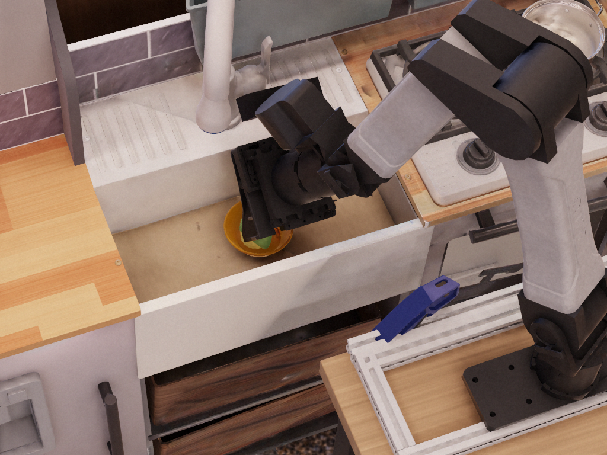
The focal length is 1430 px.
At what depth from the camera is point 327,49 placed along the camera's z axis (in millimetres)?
1674

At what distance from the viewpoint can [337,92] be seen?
64.63 inches

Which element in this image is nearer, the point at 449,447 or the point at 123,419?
the point at 449,447

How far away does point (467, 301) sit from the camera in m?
1.48

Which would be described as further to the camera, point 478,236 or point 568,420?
point 478,236

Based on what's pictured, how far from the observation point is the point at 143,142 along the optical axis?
158.9cm

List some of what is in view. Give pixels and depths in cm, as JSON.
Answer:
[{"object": "tap lever", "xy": [254, 74], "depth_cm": 157.3}, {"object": "tap spout", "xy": [207, 116], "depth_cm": 141.2}]

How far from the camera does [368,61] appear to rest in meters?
1.66

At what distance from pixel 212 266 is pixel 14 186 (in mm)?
238

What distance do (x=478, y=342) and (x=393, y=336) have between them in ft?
0.32

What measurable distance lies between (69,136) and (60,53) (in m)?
0.13

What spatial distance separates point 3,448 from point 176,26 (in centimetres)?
52.2

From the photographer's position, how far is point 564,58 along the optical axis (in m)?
1.16

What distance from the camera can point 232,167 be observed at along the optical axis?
1.62 meters

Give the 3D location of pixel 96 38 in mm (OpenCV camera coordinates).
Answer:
(-223, -204, 1543)

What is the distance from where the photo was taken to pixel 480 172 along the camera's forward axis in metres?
1.57

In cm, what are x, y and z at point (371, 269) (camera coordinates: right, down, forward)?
(7.6, 4.7, 159.9)

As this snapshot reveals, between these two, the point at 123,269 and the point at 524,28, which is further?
the point at 123,269
